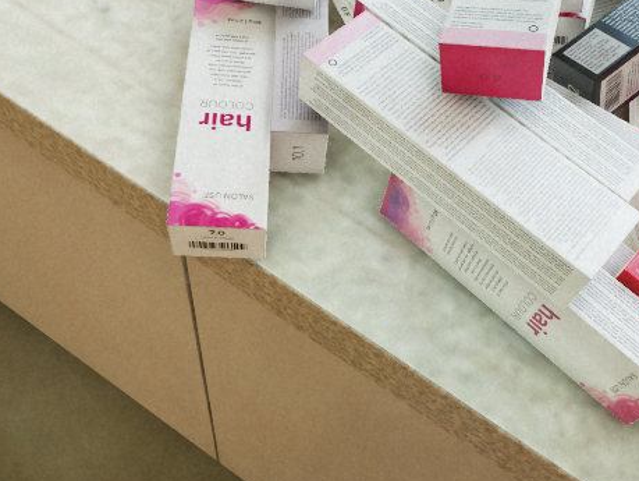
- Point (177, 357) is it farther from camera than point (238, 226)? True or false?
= True
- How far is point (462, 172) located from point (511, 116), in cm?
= 4.3
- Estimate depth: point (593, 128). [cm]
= 32.2
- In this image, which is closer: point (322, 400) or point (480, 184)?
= point (480, 184)
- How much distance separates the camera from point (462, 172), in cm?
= 30.2
